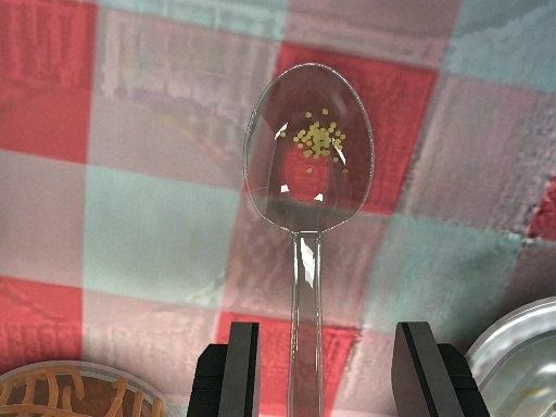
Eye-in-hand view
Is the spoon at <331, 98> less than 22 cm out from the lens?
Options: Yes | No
Yes
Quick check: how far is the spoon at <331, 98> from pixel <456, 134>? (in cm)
4 cm
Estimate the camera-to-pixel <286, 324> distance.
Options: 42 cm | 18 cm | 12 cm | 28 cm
18 cm
